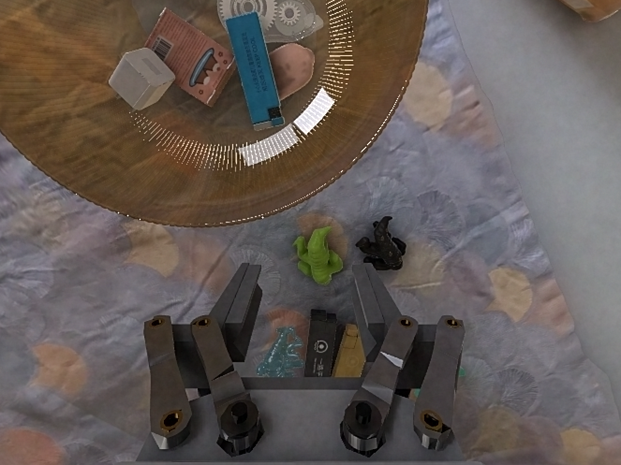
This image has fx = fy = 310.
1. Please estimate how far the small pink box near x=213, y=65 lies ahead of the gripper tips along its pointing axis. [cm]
6.5
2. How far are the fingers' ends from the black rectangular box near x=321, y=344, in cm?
11.5
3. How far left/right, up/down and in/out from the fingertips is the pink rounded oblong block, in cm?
1.5 left, 14.3 up, 7.3 forward
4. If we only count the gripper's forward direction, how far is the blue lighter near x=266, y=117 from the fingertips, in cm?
5.8
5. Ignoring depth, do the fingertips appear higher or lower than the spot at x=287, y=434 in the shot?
higher
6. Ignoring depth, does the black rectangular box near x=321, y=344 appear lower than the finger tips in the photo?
yes
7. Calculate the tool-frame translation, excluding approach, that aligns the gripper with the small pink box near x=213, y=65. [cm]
6.9 left, 13.5 up
